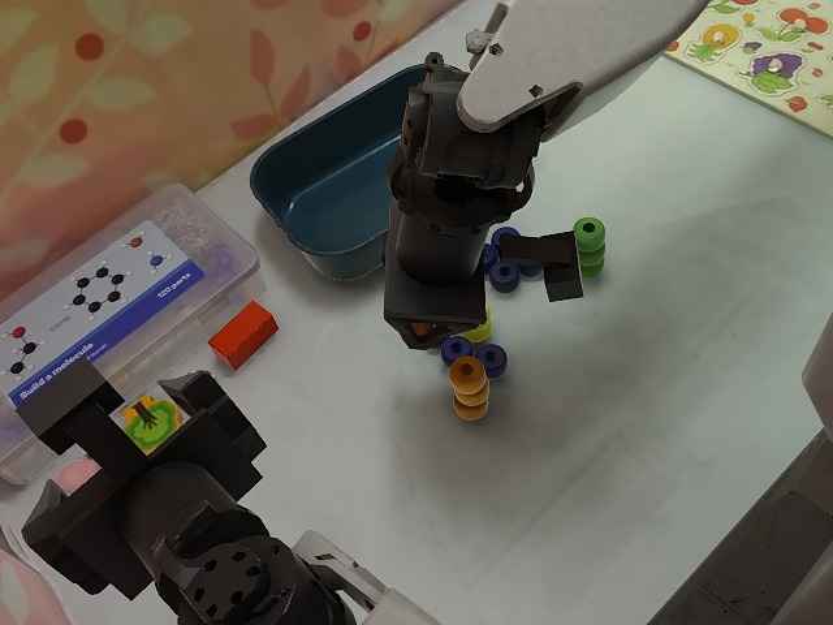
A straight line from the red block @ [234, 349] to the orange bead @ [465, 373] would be 20.7 centimetres long.
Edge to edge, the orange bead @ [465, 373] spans 2.8 centimetres.
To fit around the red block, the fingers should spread 3.5 centimetres.
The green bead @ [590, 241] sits 71.1 centimetres from the camera.
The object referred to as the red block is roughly 6.0 centimetres long.
